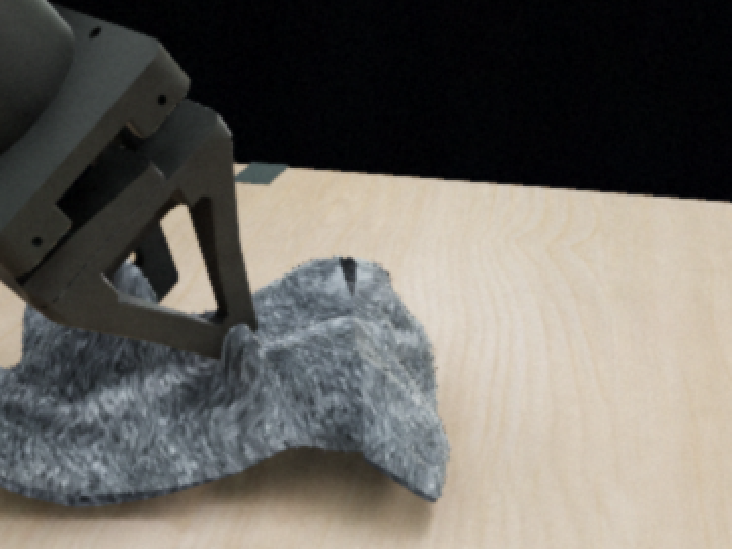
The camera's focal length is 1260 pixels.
[request] Is the separation between the grey cloth near x=76, y=440 and the camera under 0.2 m? Answer yes or no.
[reply] no
[request] Quick one: depth of the spot at x=447, y=84?
[reply] 1.655 m
[request] Camera distance of the spot at x=258, y=448?
[reply] 0.359 m
